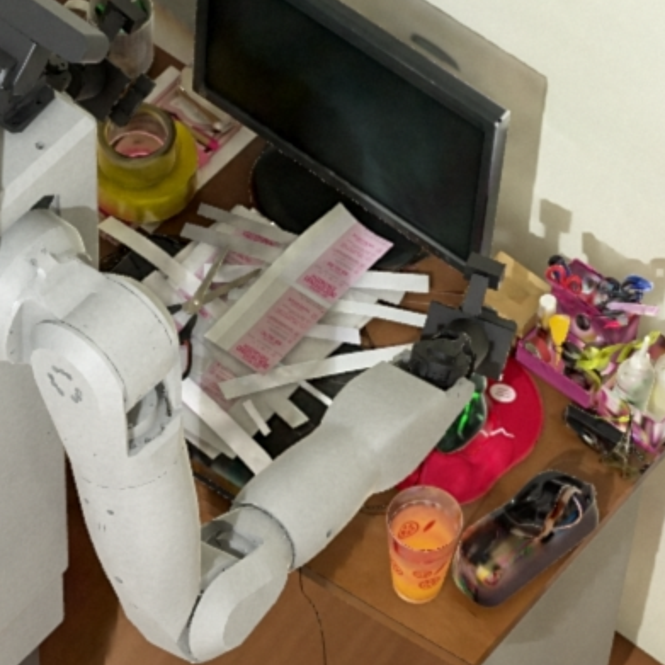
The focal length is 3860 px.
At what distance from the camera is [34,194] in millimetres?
3682

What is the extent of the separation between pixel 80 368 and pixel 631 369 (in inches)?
40.17

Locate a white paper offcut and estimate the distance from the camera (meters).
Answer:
(254, 381), 4.510 meters

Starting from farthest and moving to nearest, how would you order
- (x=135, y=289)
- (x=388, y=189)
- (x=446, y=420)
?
(x=388, y=189)
(x=446, y=420)
(x=135, y=289)

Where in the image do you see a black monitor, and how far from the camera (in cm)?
[446,165], 445.1 cm

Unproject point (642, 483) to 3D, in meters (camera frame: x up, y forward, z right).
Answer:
(-0.184, 4.682, 0.376)

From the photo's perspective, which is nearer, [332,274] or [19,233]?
[19,233]

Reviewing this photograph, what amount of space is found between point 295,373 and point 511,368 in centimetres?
26.2

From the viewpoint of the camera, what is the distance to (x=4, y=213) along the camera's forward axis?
365.0cm

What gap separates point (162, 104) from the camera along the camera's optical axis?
15.674 feet

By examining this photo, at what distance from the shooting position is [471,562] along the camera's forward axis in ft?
14.26

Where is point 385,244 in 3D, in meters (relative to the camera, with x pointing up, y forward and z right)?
(0.106, 4.641, 0.063)

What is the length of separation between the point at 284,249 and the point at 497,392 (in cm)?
31.4

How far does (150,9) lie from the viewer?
4762 millimetres

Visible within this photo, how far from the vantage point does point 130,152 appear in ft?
15.48

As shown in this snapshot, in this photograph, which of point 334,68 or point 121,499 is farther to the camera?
point 334,68

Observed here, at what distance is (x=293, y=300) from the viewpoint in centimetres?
457.8

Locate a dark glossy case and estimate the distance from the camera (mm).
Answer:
(488,582), 4334 mm

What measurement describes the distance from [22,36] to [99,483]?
0.45 metres

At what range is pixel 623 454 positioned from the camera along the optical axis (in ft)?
14.73
